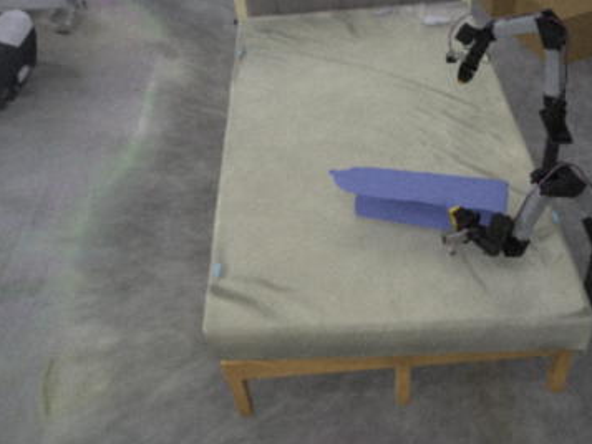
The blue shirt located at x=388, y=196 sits 7.2 ft from the camera.
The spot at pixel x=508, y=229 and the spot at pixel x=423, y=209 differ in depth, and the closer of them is the spot at pixel x=508, y=229.
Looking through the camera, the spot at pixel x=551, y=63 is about 8.0 ft away.
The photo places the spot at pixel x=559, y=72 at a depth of 8.0 ft.
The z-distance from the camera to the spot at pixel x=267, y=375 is 7.4 ft.
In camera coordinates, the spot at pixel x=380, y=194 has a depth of 7.3 ft.
